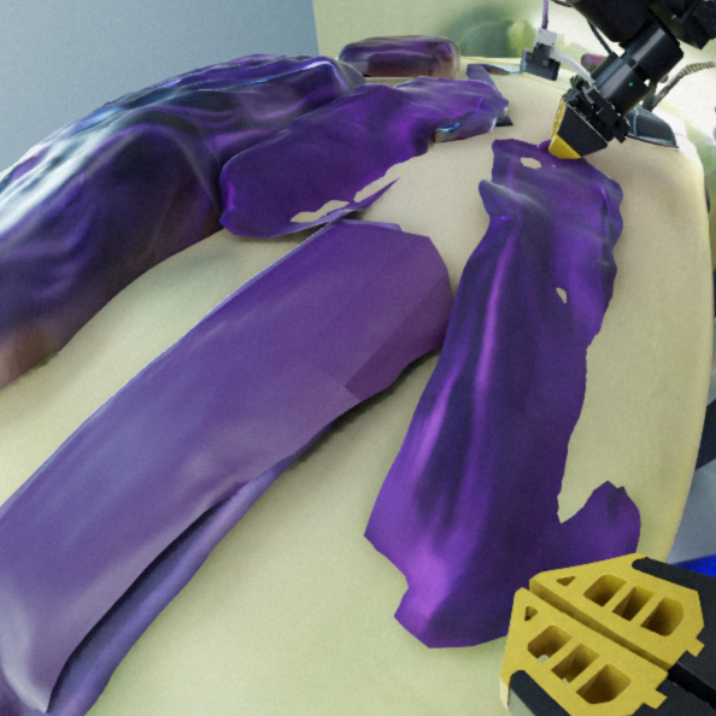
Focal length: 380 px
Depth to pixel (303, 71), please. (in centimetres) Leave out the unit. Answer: 32.9
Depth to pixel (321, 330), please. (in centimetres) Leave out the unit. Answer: 21.4
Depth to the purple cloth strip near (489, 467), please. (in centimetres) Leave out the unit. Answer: 16.5
